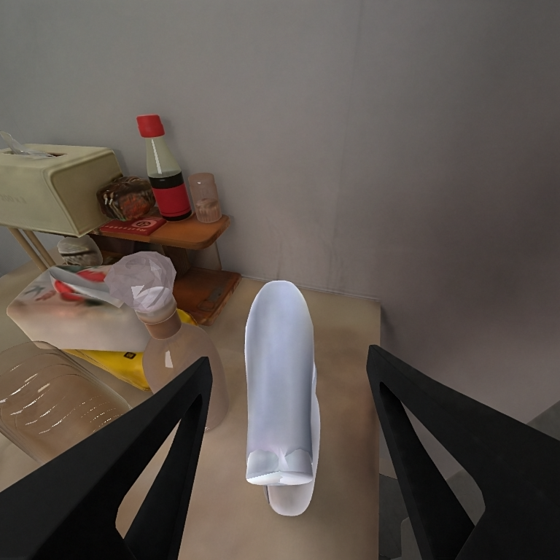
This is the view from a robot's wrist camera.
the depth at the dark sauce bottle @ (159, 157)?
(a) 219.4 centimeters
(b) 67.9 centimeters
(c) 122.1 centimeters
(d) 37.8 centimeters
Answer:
(d) 37.8 centimeters
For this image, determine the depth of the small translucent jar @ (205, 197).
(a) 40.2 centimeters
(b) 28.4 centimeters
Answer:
(a) 40.2 centimeters
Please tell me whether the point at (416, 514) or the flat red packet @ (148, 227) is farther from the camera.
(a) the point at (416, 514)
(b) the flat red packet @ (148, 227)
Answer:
(b) the flat red packet @ (148, 227)
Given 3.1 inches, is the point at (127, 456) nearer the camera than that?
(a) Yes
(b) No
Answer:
(a) Yes
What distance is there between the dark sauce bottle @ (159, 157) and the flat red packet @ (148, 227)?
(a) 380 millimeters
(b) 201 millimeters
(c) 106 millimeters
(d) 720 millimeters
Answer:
(c) 106 millimeters
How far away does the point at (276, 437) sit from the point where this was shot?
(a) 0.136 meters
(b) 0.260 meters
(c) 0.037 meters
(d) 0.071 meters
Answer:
(d) 0.071 meters
